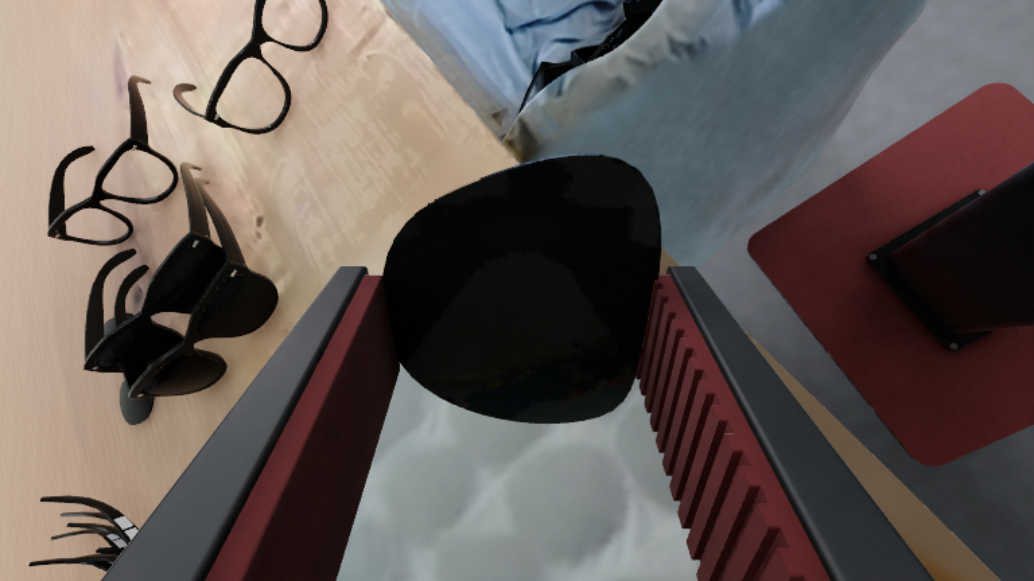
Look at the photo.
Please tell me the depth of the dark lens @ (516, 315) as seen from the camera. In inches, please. 3 inches
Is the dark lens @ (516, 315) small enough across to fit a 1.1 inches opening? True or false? false
